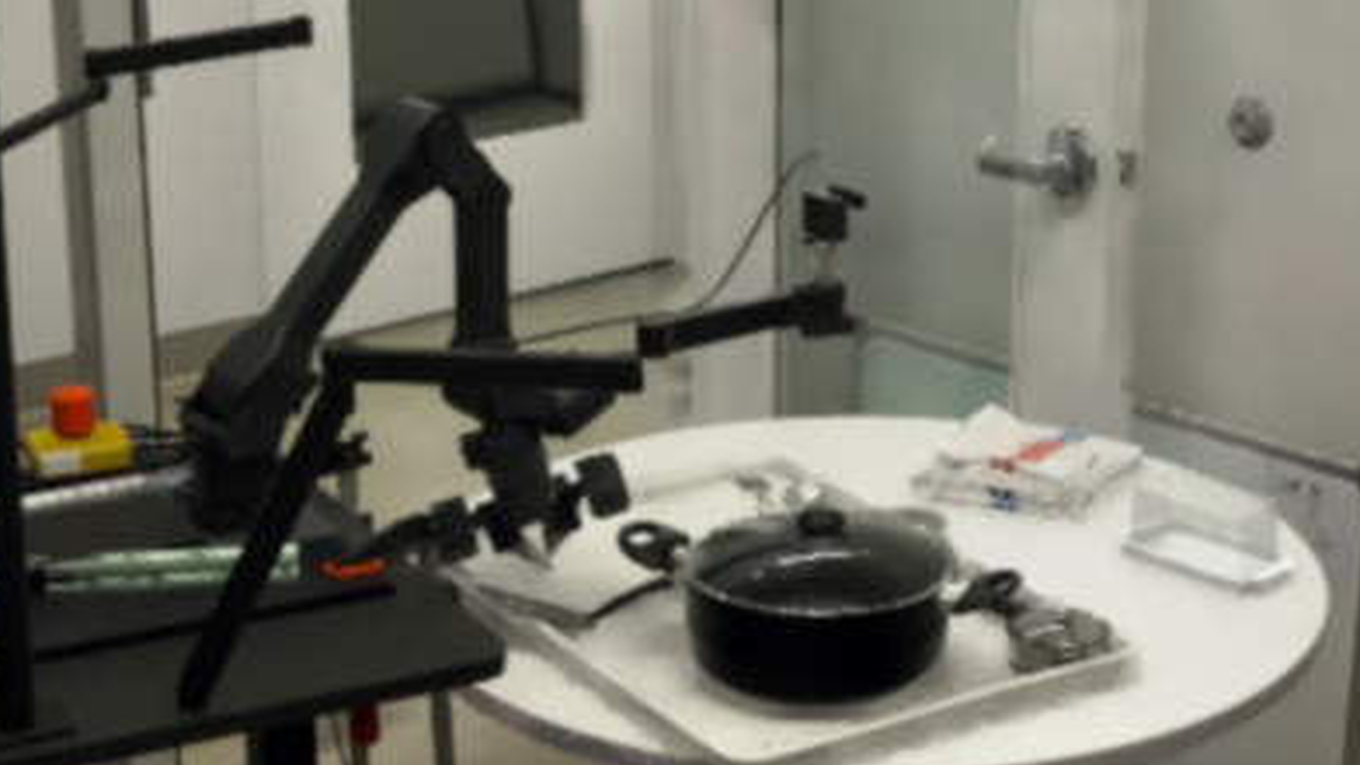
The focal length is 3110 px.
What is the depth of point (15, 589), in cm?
228.0
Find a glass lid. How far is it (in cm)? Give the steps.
Location: (871, 575)
Opposite edges: (686, 559), (956, 559)
Apparent size = 956 - 686 = 270 px
Actual size ~ 24.5 cm
Distance from the camera = focal length * actual size / apparent size = 3110 * 24.5 / 270 = 282.2 cm
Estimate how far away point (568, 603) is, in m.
2.98
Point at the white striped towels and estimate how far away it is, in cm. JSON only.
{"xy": [930, 488], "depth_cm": 329.4}
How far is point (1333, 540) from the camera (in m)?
3.82
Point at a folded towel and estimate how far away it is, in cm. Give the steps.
Location: (1010, 443)
Opposite edges: (943, 438), (1095, 462)
Apparent size = sqrt((1095 - 943)**2 + (462 - 438)**2) = 154 px
Actual size ~ 16.6 cm
Distance from the camera = focal length * actual size / apparent size = 3110 * 16.6 / 154 = 335.2 cm
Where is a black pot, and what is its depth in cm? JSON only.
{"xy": [732, 658], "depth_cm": 274.5}
